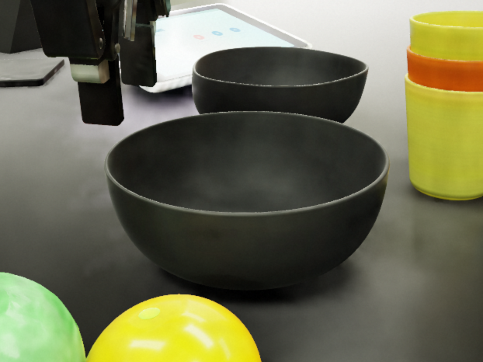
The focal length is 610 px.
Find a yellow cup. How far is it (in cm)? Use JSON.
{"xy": [467, 43], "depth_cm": 38.7}
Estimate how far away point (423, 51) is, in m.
0.410
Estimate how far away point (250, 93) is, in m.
0.518
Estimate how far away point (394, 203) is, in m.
0.443
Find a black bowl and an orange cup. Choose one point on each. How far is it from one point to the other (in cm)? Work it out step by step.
Black bowl: pixel (297, 219), depth ≈ 29.3 cm
Orange cup: pixel (452, 74), depth ≈ 39.7 cm
Difference in the image plane ≈ 14.9 cm
Depth difference = 39.7 − 29.3 = 10.4 cm
Distance = √(difference in the image plane² + depth difference²) = √(14.9² + 10.4²) = 18.2 cm
